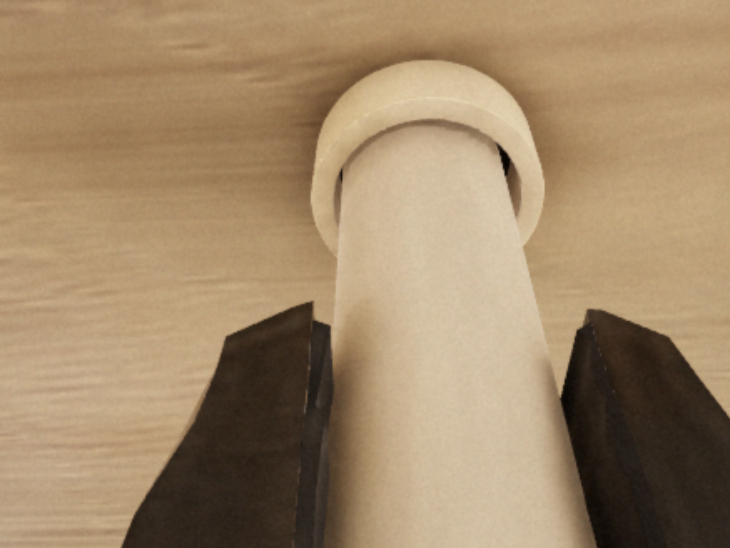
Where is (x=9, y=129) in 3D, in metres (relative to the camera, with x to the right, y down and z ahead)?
(-0.067, -0.027, 0.140)

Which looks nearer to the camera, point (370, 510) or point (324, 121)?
point (370, 510)

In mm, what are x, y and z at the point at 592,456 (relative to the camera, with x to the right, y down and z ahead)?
(24, 19, 77)

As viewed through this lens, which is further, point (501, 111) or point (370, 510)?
point (501, 111)

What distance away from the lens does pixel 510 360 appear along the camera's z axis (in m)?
0.08

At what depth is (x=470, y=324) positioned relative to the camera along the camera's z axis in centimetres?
8.5

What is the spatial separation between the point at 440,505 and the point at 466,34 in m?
0.09

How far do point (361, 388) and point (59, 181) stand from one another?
0.09 metres

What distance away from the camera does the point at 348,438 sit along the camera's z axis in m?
0.08

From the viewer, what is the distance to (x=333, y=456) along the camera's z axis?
82 millimetres

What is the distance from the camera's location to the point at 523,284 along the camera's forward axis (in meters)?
0.10

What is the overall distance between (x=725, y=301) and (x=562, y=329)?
0.117 feet

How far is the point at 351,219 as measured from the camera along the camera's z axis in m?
0.11

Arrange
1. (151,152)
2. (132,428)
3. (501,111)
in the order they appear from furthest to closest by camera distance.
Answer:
(132,428) > (151,152) > (501,111)

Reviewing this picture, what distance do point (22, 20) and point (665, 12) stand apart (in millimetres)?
108

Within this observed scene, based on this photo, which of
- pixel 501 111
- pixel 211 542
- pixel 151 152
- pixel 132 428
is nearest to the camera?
pixel 211 542

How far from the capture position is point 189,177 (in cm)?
14.6

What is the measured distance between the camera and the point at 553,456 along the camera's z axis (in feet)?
0.25

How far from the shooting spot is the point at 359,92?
0.13 metres

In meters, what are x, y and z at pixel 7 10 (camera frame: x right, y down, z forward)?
(-0.060, -0.044, 0.126)

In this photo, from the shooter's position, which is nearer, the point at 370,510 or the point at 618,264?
the point at 370,510

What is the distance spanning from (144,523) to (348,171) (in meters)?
0.08
